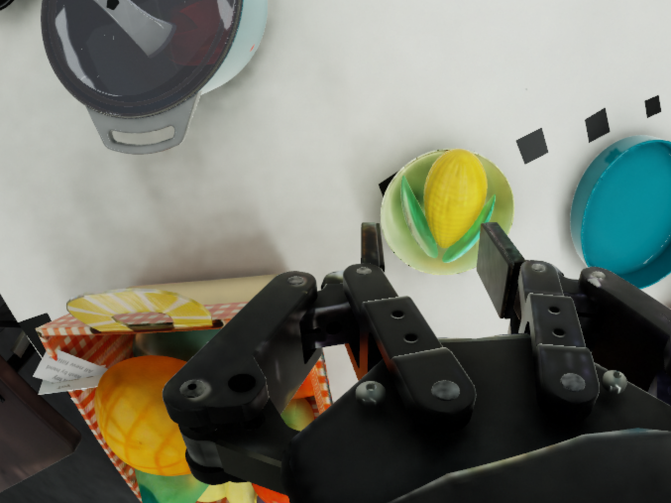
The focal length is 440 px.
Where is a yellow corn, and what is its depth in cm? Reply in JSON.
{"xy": [464, 215], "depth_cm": 22.8}
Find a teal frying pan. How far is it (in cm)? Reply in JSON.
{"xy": [644, 199], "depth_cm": 27.4}
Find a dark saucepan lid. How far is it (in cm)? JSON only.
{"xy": [139, 38], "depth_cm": 16.7}
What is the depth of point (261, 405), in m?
0.08
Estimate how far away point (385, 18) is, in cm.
24.3
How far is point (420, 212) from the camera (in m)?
0.26
